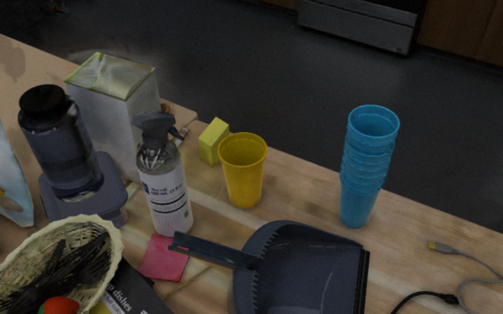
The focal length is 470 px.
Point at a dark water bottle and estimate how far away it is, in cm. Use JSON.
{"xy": [70, 154], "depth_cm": 74.3}
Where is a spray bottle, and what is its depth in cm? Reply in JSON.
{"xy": [156, 174], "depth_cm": 71.5}
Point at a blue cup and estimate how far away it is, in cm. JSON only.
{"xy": [381, 120], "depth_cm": 73.0}
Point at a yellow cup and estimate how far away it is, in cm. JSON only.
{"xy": [247, 185], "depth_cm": 83.2}
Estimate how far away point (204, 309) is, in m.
0.746
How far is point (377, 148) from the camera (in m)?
0.688
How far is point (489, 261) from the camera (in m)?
0.793
